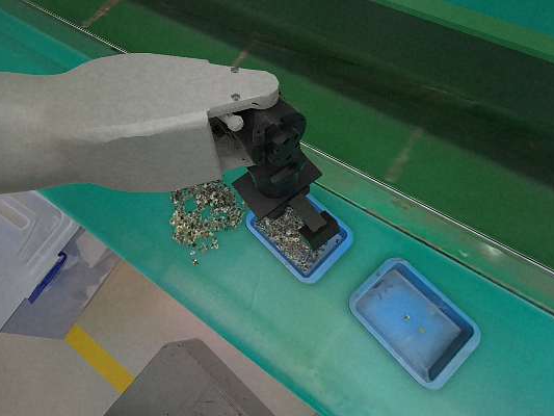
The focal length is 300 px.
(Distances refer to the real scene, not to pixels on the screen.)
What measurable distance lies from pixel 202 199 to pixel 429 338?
428mm

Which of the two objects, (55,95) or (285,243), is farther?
(285,243)

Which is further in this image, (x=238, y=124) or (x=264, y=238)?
(x=264, y=238)

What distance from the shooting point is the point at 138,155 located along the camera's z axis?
234 millimetres

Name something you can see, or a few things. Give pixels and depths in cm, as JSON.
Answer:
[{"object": "blue plastic tray", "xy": [330, 249], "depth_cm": 49.1}]

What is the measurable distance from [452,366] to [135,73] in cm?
50.5

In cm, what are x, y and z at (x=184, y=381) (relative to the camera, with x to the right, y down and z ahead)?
(-27.5, 51.4, 88.0)

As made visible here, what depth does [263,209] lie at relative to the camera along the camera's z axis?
375 mm

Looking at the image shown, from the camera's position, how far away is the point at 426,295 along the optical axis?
450mm

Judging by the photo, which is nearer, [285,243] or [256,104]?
[256,104]

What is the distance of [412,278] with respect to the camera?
0.455m

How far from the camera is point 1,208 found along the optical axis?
1022 mm

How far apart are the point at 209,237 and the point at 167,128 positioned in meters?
0.319

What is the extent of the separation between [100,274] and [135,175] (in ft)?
3.839

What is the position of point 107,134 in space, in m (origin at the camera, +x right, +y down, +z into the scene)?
(-0.122, -0.053, 0.213)

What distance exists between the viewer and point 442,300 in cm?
43.3

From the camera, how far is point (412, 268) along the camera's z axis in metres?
0.452

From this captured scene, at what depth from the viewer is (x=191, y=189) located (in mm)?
549
